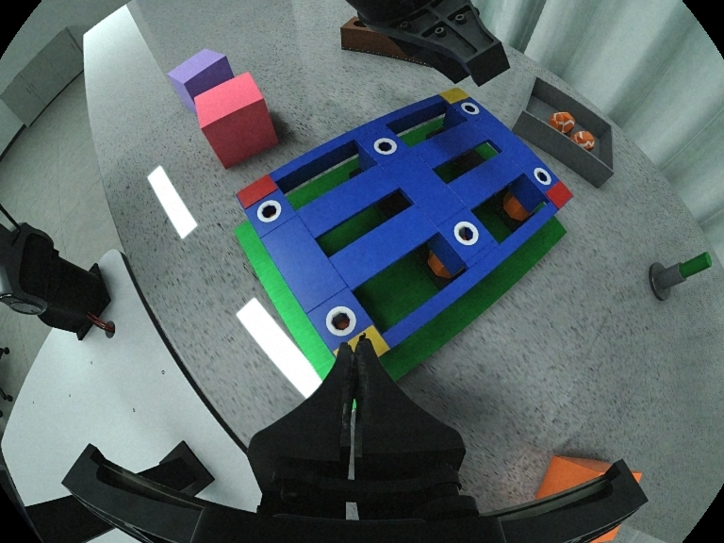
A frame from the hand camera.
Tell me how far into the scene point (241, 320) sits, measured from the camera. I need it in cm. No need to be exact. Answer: about 21 cm
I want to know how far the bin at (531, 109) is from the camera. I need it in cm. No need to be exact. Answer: about 28 cm
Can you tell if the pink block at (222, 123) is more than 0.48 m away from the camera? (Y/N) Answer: N
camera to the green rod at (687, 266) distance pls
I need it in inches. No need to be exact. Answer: about 6 in
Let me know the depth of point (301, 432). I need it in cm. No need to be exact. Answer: about 5 cm
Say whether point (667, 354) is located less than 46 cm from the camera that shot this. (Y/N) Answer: Y
